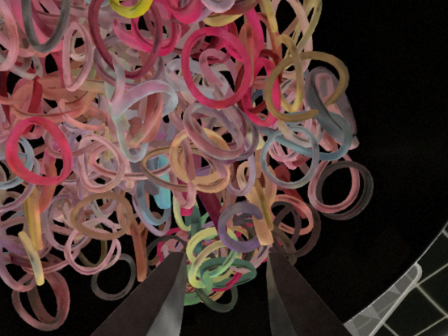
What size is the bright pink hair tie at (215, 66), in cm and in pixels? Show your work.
Real span ≈ 1.9 cm
Edges: (184, 79), (248, 54)
Apparent span = √((248 − 184)² + (79 − 54)²) = 69 px
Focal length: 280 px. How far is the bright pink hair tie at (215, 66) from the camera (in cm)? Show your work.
Depth = focal length × real span / apparent span = 280 × 1.9 / 69 = 7.7 cm
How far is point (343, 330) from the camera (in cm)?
5.4
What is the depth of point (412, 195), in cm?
7.7
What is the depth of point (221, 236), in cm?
9.9
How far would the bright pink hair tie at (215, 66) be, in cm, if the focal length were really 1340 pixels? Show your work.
Depth = focal length × real span / apparent span = 1340 × 1.9 / 69 = 36.9 cm
